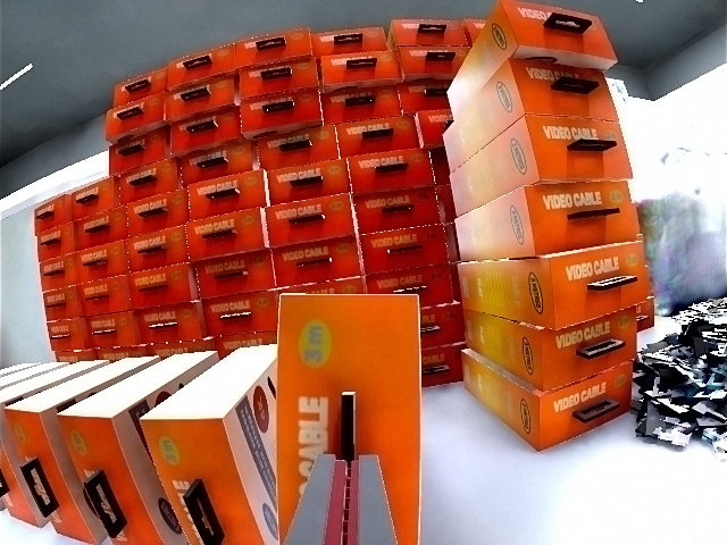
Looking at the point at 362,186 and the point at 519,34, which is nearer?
the point at 519,34

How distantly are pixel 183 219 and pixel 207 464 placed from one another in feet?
1.098

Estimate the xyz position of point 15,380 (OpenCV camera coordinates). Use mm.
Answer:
(-315, 98, 191)

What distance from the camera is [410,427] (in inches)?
3.94

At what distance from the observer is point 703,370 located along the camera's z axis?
181mm

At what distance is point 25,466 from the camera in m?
0.112

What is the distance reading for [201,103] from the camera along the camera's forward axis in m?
0.374

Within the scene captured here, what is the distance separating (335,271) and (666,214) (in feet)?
1.652

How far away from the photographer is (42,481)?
0.121m

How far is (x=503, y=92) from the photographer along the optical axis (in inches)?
8.49

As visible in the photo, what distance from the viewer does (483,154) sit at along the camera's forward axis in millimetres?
267

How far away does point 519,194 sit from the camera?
0.687ft

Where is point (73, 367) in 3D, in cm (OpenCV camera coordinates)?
(-28.3, 9.3, 24.8)

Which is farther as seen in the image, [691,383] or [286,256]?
[286,256]

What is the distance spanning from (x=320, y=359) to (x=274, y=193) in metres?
0.328

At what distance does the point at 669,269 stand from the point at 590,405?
0.353 meters

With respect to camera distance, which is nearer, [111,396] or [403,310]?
[403,310]

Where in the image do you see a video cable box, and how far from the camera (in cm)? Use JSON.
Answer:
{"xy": [521, 28], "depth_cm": 18.4}
